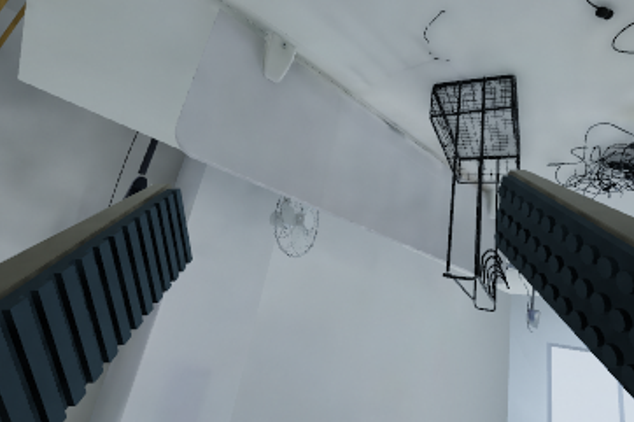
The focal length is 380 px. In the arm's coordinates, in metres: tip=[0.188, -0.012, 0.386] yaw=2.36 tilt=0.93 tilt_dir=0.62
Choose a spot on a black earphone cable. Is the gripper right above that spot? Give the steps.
Black earphone cable: at (603, 14)
Spot straight below the gripper: above the image
Error right in the image ≈ 0.220 m
Error up in the image ≈ -0.216 m
Image right, in the arm's axes = (cos(yaw), sin(yaw)) = (cos(2.36), sin(2.36)) = (-0.710, 0.704)
Image up, in the arm's axes = (-sin(yaw), cos(yaw)) = (-0.704, -0.710)
Move = error right × image right + error up × image up = 0.220 × (-0.710, 0.704) + (-0.216) × (-0.704, -0.710) = (-0.004, 0.308) m
New position = tip + move = (0.188, -0.012) + (-0.004, 0.308) = (0.184, 0.296) m
Length of the move = √((-0.004)² + 0.308²) = 0.308 m
Lined up (within 0.02 m)? 0.308 ≥ 0.02, so no
